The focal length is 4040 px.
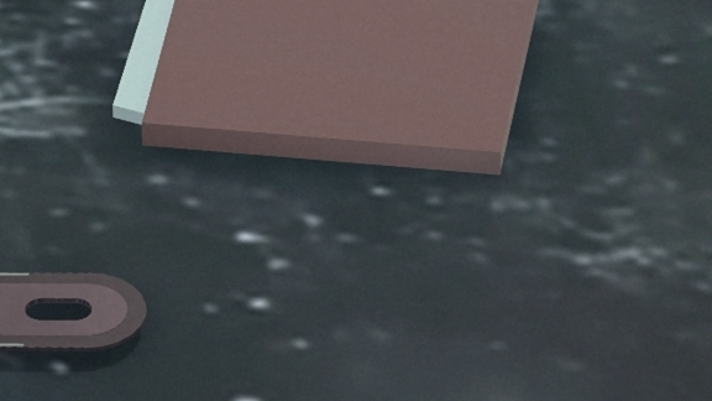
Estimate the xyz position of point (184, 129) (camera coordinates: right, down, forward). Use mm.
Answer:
(-23, -9, 533)

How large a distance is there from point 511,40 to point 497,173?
0.085 feet

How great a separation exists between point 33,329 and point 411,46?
77mm

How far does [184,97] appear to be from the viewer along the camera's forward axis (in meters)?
0.54

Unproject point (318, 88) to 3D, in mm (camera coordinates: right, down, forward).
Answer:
(-5, -15, 540)

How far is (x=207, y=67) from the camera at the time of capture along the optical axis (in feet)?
1.78

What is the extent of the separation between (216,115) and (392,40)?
0.03m

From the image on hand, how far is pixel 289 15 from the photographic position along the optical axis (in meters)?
0.55

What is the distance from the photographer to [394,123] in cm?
53.4

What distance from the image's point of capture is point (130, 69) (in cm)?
54.4

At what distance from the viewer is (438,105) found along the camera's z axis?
0.54m

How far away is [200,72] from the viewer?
1.779ft

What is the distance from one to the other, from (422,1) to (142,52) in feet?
0.13

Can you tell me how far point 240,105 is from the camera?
0.54 m

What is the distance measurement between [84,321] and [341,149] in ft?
0.16

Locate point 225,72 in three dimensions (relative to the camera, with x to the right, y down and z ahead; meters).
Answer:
(-0.018, -0.017, 0.542)

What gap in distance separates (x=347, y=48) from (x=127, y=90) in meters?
0.03

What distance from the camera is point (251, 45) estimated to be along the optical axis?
548mm
